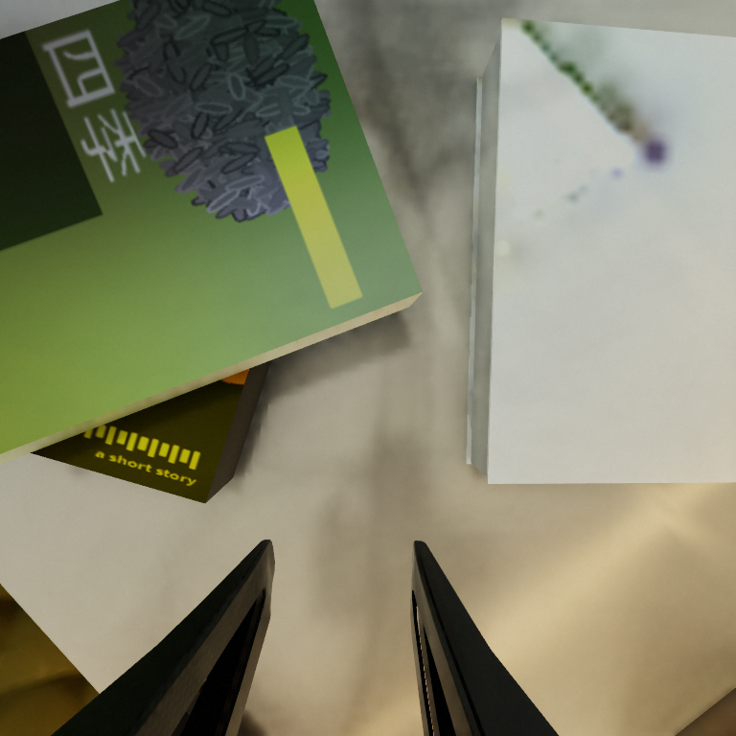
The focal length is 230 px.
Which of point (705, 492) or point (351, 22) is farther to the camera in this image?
point (705, 492)

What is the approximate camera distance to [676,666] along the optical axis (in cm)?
18.9

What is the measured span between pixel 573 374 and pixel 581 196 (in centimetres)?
11.3

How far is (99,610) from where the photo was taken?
0.168 m

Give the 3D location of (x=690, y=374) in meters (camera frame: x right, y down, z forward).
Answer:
(0.214, 0.004, 0.150)

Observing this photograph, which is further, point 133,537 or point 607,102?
point 133,537

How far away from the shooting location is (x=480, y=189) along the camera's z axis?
0.540 ft

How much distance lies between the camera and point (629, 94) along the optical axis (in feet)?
0.469

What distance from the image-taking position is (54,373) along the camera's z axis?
0.103m

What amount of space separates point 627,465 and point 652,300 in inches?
4.31

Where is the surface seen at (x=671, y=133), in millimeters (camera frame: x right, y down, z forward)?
(195, -150, 145)

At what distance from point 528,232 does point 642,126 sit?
0.101 meters

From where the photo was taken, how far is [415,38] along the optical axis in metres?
0.166

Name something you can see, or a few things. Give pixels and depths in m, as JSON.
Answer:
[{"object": "dark covered book", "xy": [178, 433], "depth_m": 0.136}]

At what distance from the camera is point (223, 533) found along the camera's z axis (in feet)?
0.558

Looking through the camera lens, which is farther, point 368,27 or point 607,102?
point 368,27

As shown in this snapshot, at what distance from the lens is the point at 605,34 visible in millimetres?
141

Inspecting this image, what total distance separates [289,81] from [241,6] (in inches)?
1.53
